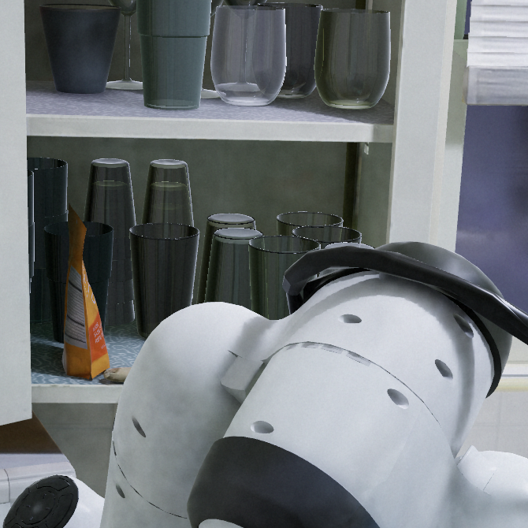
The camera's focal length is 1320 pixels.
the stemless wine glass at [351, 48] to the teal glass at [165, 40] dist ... 0.21 m
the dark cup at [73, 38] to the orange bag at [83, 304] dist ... 0.32 m
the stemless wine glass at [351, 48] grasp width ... 0.09 m
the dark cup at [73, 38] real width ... 0.08 m
